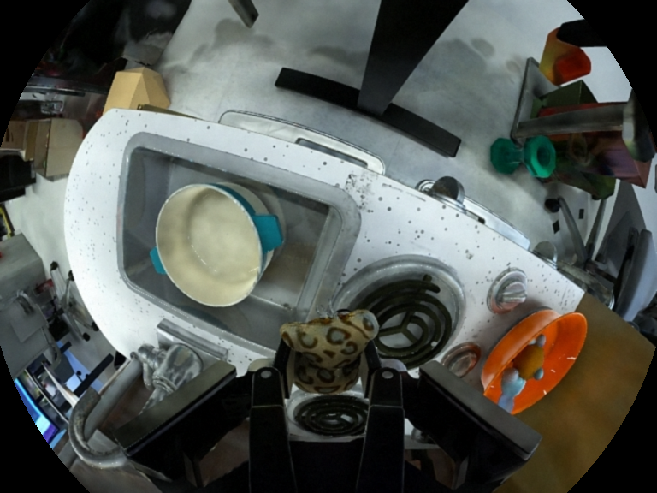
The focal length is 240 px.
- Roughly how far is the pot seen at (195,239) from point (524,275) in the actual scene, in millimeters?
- 375 mm
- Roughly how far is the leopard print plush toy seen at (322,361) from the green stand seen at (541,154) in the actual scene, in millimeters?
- 825 mm
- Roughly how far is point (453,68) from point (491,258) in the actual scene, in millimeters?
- 776 mm
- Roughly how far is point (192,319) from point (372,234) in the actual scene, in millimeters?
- 206 mm
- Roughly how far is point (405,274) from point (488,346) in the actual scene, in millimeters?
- 160 mm
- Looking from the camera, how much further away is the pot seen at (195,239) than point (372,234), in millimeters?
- 75 mm
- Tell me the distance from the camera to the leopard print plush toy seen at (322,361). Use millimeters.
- 101 mm
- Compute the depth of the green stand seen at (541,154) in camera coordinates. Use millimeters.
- 473 mm
